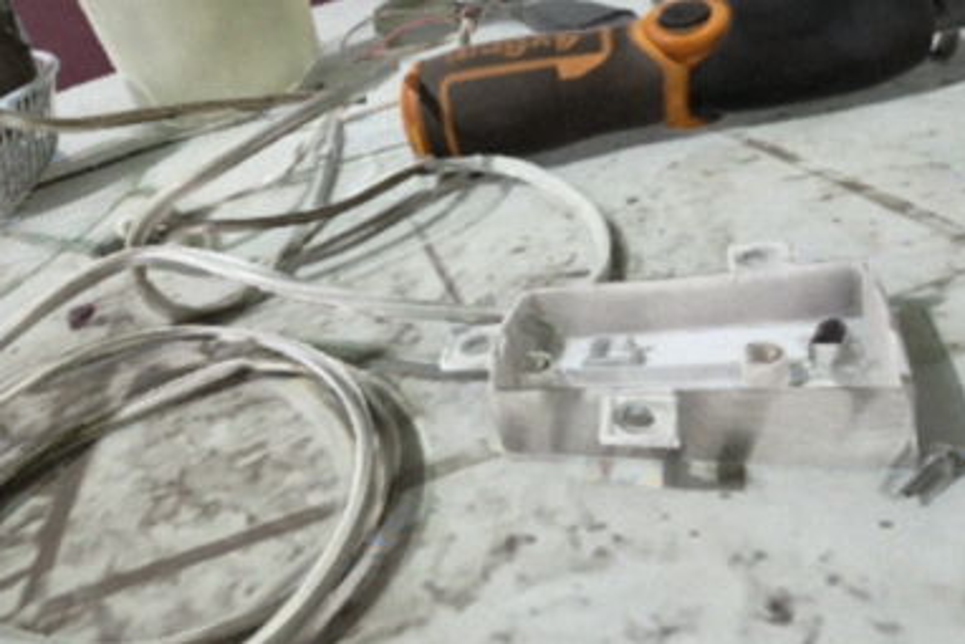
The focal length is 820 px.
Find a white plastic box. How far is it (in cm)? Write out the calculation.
Pixel: (716, 372)
Edge pixels: (447, 339), (906, 357)
Apparent size = sqrt((906 - 447)^2 + (357 - 339)^2) = 459 px
Real size: about 8.7 cm
Distance = focal length * real size / apparent size = 820 * 8.7 / 459 = 15.5 cm
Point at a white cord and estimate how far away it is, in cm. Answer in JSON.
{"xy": [145, 220], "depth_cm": 24.6}
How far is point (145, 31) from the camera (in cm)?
46.9
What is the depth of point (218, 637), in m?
0.136
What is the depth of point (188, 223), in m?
0.278
